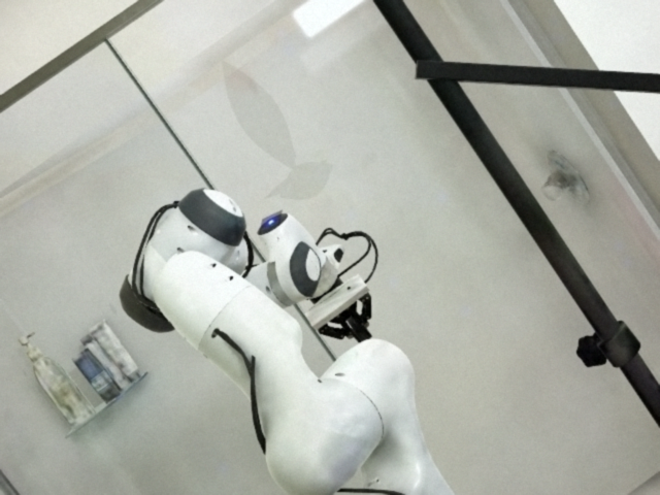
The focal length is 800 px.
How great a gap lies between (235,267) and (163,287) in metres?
0.280

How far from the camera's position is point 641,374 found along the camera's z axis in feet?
3.084

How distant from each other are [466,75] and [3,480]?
1.392 meters

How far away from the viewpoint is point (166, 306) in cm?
100.4

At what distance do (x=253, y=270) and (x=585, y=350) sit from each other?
0.704 m

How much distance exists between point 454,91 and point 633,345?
0.365 meters

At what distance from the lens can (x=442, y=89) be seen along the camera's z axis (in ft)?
2.967

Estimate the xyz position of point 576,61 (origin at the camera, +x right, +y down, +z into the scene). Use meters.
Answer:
(0.518, -0.390, 1.670)

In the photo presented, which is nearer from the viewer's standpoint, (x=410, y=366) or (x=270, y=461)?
(x=270, y=461)

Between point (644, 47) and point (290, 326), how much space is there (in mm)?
1051

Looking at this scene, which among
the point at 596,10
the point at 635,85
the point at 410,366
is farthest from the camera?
the point at 596,10

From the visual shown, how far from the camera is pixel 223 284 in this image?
39.18 inches

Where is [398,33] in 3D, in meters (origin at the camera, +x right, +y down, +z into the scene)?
(0.078, -0.242, 0.902)

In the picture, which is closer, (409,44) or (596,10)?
(409,44)

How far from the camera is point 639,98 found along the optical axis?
5.296ft

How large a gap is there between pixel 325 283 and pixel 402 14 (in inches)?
30.00

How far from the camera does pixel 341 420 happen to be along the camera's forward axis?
3.016 ft

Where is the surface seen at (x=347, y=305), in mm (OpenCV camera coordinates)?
(33, 113, 1545)

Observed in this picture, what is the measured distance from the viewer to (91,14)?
7.834 feet

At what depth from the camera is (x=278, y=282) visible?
145.5cm

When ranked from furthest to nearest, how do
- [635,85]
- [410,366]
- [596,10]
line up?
[596,10] → [410,366] → [635,85]

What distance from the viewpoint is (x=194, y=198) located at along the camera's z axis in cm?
108.6

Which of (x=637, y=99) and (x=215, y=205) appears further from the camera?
(x=637, y=99)
